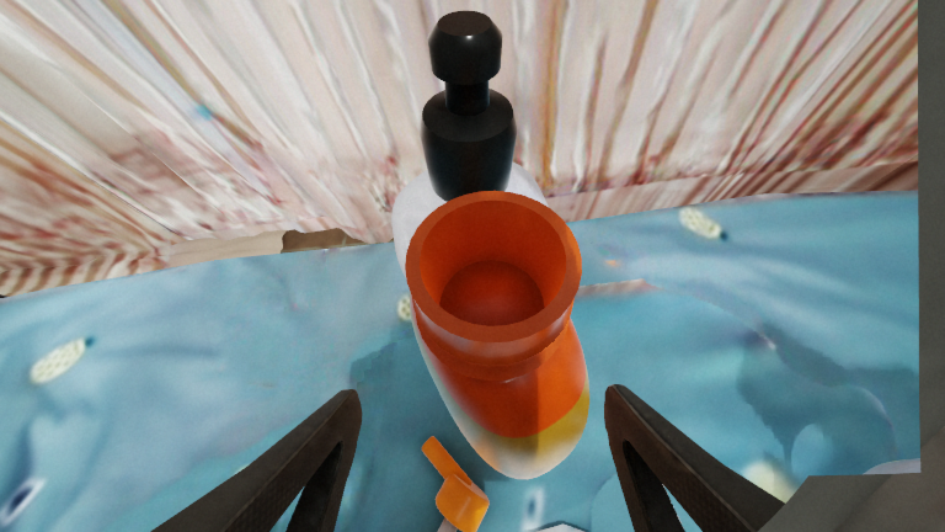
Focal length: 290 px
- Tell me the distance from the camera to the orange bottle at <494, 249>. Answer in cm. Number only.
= 5.7
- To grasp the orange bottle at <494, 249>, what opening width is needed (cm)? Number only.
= 3.2
